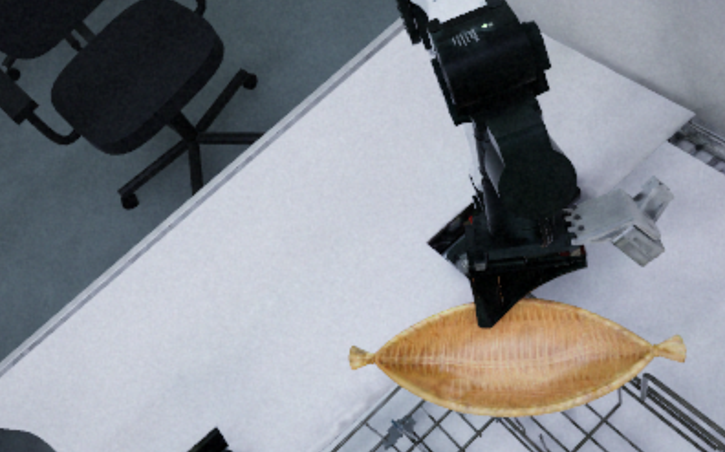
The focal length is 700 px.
the spot at 418,430 distance from lens:
92.6 centimeters
range the orange leaf shaped plate near 526,350 to the spot at 227,390:
51.6 centimeters
more remote of the spot at 200,255 and the orange leaf shaped plate near 526,350:
The spot at 200,255
the spot at 138,418 z distance from camera:
105.7 centimeters
